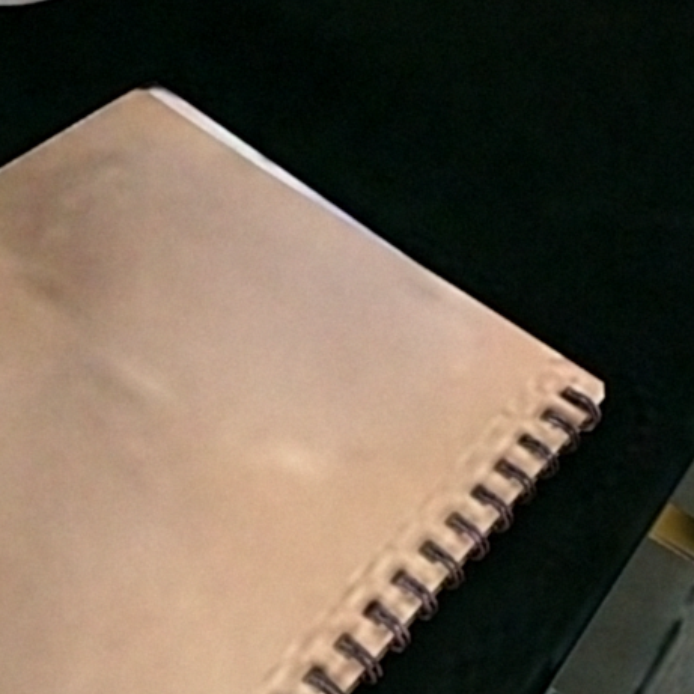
* **pixel [678, 351] camera range:** 0.245 m.
* **pixel [264, 592] camera range:** 0.196 m.
* **pixel [271, 580] camera range:** 0.198 m.
* **pixel [53, 583] camera range:** 0.196 m.
* **pixel [63, 319] camera range:** 0.234 m.
* **pixel [602, 345] camera range:** 0.246 m.
* **depth reading for pixel [404, 163]:** 0.281 m.
